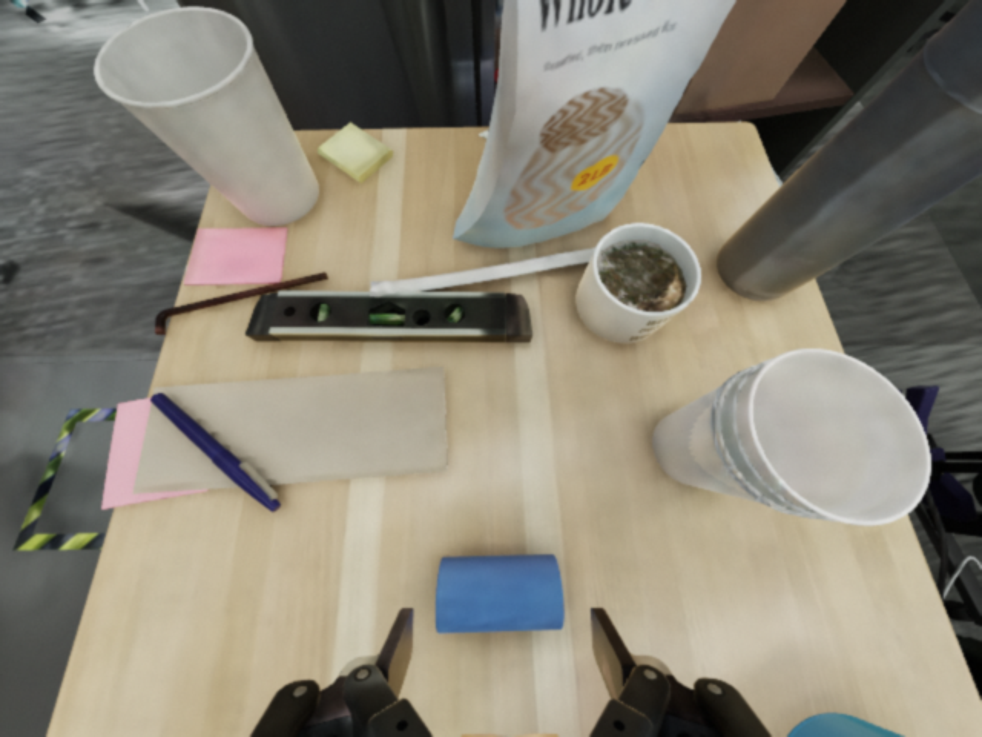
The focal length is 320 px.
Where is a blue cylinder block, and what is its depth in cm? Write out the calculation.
Pixel: (459, 605)
Endpoints: (436, 595), (562, 592)
Size in pixels = √((562 − 436)² + (595 − 592)²) = 126 px
Real size ≈ 7.5 cm
Depth = focal length × real size ÷ size in pixels = 320 × 7.5 ÷ 126 = 19.0 cm
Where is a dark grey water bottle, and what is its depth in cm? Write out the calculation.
Pixel: (884, 180)
Endpoints: (841, 129), (922, 211)
Size in pixels = √((922 − 841)² + (211 − 129)²) = 115 px
Real size ≈ 6.7 cm
Depth = focal length × real size ÷ size in pixels = 320 × 6.7 ÷ 115 = 18.6 cm
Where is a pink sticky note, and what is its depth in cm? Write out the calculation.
Pixel: (233, 255)
Endpoints: (190, 257), (283, 255)
Size in pixels = √((283 − 190)² + (257 − 255)²) = 93 px
Real size ≈ 8.7 cm
Depth = focal length × real size ÷ size in pixels = 320 × 8.7 ÷ 93 = 29.9 cm
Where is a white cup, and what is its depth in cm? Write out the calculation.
Pixel: (166, 79)
Endpoints: (181, 157), (262, 64)
Size in pixels = √((262 − 181)² + (157 − 64)²) = 123 px
Real size ≈ 9.1 cm
Depth = focal length × real size ÷ size in pixels = 320 × 9.1 ÷ 123 = 23.7 cm
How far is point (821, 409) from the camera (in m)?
0.182
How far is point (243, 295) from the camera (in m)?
0.289
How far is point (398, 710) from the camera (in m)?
0.095
